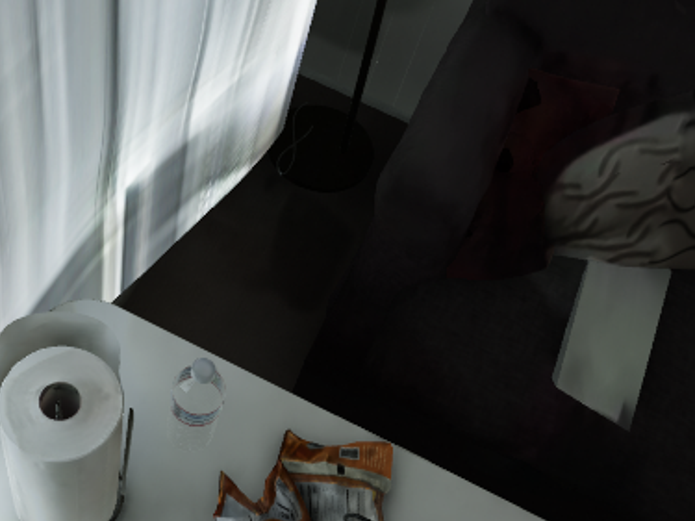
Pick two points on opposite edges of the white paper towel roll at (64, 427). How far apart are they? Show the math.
Real size ≈ 11.6 cm
Edge pixels: (0, 432), (121, 423)
Apparent size = √((121 − 0)² + (432 − 423)²) = 121 px
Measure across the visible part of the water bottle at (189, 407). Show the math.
Real size ≈ 5.9 cm
Edge pixels: (170, 405), (220, 412)
Apparent size = √((220 − 170)² + (412 − 405)²) = 50 px
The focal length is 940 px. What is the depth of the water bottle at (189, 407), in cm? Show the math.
Depth = focal length × real size ÷ apparent size = 940 × 5.9 ÷ 50 = 110.9 cm
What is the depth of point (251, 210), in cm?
236.7
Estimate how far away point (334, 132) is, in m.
2.51
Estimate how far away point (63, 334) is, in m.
1.02
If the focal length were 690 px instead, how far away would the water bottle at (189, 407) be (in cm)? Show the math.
Depth = focal length × real size ÷ apparent size = 690 × 5.9 ÷ 50 = 81.4 cm
